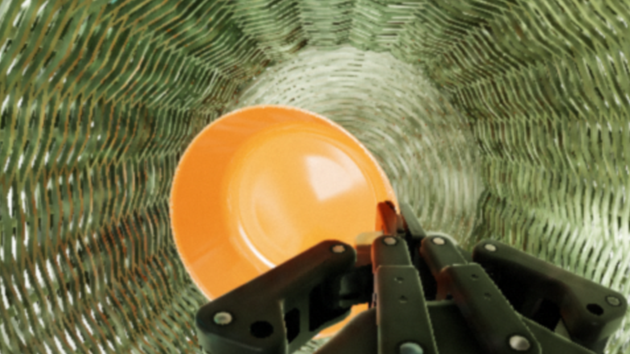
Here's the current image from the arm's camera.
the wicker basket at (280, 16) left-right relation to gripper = Left
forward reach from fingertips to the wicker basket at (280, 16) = 0.3 in
